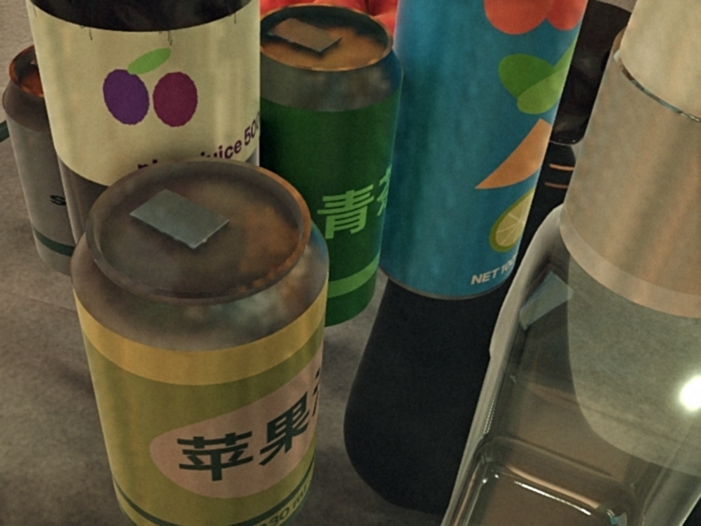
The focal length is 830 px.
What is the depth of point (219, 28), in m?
0.217
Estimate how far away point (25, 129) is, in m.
0.299
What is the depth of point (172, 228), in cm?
20.9
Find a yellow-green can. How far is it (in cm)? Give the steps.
Pixel: (218, 415)
Endpoints: (83, 341), (322, 341)
Size in the image = 322 - 83 = 239 px
Actual size ≈ 6.1 cm
Distance from the camera = focal length · actual size / size in the image = 830 · 6.1 / 239 = 21.2 cm
